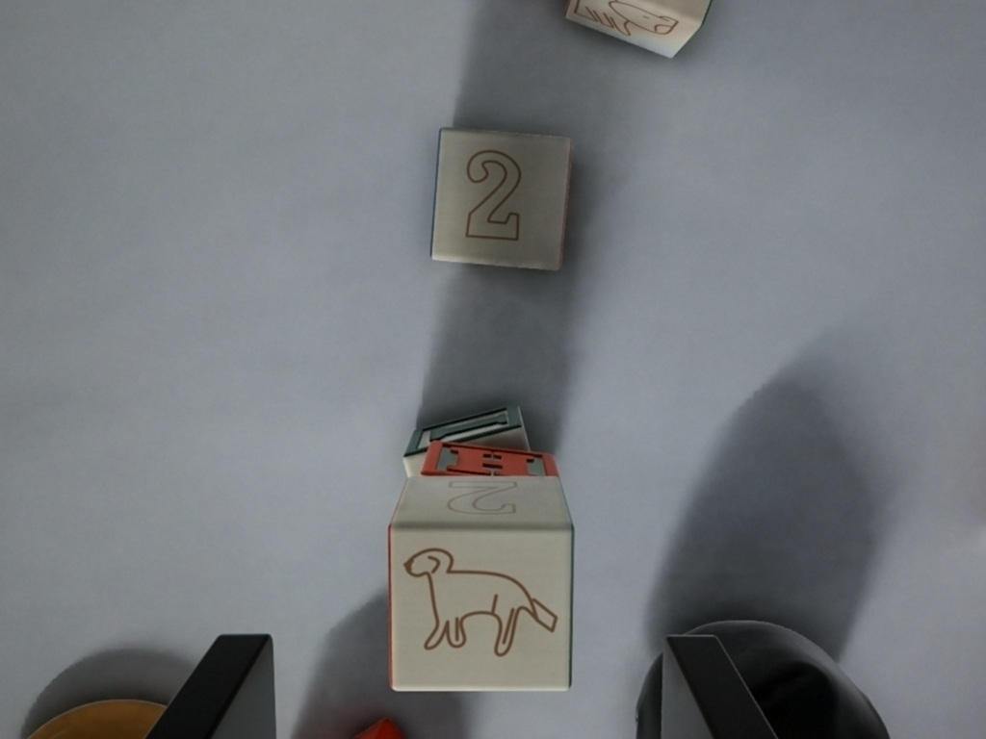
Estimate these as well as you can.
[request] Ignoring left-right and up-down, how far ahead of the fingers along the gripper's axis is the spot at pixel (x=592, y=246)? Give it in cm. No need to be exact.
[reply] Approximately 11 centimeters
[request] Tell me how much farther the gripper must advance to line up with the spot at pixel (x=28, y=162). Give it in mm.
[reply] Approximately 110 millimeters
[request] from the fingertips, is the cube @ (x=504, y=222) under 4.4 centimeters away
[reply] No
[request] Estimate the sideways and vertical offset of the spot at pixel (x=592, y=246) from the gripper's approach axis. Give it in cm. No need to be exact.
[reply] 3 centimeters right / 6 centimeters up
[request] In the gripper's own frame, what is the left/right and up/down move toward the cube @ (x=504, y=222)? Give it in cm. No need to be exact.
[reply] 1 centimeter right, then 7 centimeters up
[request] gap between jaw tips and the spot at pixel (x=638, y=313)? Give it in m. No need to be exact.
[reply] Approximately 0.13 meters
